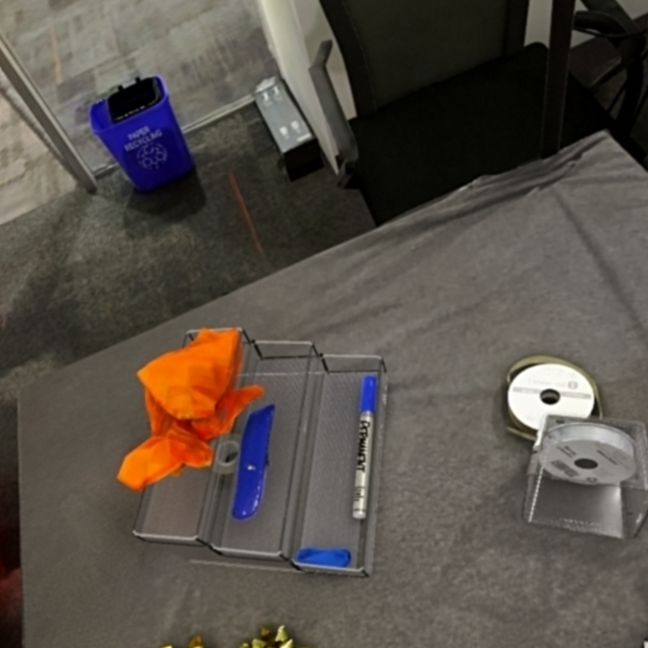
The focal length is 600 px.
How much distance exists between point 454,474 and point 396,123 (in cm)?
99.8

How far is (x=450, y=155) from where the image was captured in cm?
133.2

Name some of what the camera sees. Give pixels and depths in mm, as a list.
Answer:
- clear plastic container [561,455]: 536 mm

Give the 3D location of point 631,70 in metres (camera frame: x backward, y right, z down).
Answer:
(-1.236, 0.563, -0.459)

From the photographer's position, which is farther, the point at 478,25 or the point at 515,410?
the point at 478,25

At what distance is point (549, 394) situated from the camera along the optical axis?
0.67 m

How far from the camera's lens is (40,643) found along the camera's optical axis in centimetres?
62.6

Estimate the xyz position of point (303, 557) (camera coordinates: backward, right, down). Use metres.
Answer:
(-0.606, -0.021, 0.246)

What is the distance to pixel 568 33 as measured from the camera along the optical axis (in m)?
0.74

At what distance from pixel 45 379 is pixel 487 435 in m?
0.63

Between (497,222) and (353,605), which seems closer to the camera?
(353,605)

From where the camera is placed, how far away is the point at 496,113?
1.37 metres

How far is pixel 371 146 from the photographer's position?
55.64 inches

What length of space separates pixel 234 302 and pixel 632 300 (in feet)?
1.64

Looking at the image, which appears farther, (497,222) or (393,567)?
(497,222)

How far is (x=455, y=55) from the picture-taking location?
146.8cm

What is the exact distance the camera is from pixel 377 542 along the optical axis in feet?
2.02

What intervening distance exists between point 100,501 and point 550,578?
1.717ft
